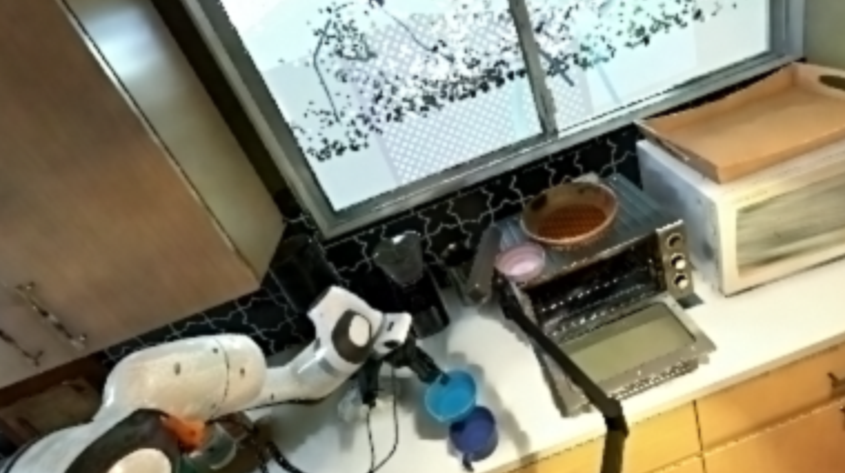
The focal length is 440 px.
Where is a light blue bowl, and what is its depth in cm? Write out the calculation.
Location: (459, 407)
Edges: (433, 415), (473, 375)
Size in pixels = sqrt((473 - 433)^2 + (415 - 375)^2) = 57 px
Real size ≈ 11.9 cm
Distance = focal length * real size / size in pixels = 440 * 11.9 / 57 = 91.9 cm
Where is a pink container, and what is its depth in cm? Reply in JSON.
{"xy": [528, 267], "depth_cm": 105.8}
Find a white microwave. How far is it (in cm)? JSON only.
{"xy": [750, 223], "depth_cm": 100.1}
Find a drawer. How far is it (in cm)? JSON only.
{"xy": [763, 398], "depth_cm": 102.0}
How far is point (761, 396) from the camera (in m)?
1.015
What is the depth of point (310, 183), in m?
1.351
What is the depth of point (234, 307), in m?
1.408
